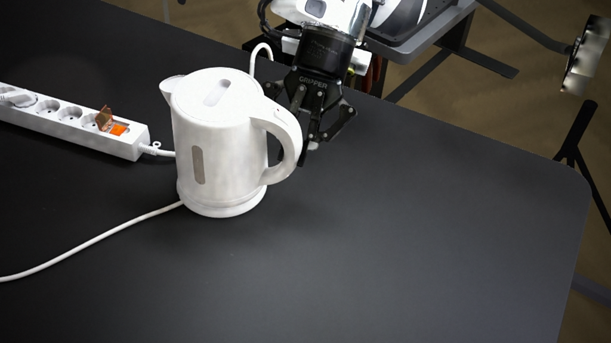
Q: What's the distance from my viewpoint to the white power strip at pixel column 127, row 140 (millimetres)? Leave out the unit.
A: 911
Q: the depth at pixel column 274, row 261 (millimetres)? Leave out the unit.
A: 818
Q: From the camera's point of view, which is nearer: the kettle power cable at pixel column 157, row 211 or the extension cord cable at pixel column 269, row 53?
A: kettle power cable
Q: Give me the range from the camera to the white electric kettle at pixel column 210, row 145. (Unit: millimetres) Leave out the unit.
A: 763
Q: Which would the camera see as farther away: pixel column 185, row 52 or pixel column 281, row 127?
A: pixel column 185, row 52
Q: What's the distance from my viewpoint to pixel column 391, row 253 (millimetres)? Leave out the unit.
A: 837
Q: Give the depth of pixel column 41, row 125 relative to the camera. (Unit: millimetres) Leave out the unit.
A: 952
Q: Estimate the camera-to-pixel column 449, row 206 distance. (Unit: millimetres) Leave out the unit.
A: 903
